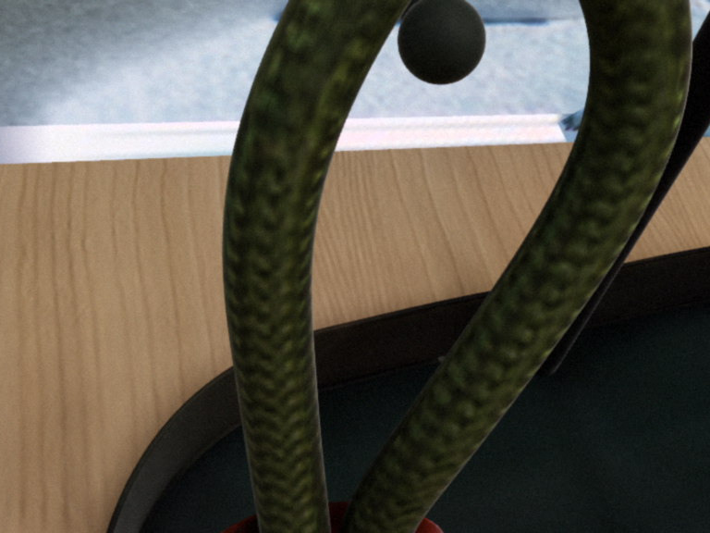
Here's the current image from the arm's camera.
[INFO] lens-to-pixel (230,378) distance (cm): 24
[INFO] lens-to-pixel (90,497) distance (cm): 24
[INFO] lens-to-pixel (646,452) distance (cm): 28
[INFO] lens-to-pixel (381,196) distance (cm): 33
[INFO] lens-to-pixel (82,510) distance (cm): 24
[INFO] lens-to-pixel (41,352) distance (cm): 27
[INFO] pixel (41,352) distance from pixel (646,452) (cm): 18
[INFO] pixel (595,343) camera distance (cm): 30
